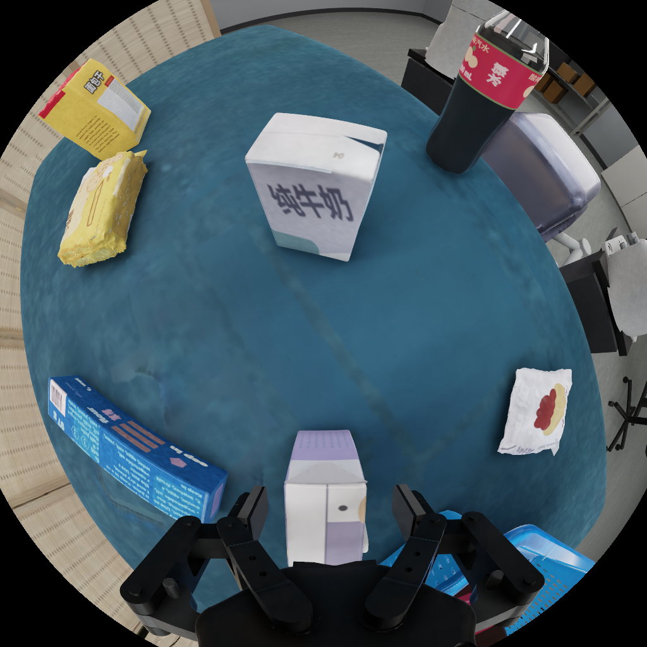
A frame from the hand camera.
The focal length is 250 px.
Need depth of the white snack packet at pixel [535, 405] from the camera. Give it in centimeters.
It's 16.5 cm away.
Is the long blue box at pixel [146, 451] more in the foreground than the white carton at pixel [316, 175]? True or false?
false
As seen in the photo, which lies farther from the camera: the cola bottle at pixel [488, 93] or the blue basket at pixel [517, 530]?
Probably the cola bottle.
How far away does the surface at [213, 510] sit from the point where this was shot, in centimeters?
Looks like 15.7 cm.
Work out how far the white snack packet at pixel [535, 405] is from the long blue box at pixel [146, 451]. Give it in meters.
Looks like 0.342 m.
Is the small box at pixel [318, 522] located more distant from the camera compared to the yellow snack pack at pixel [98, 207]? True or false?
false
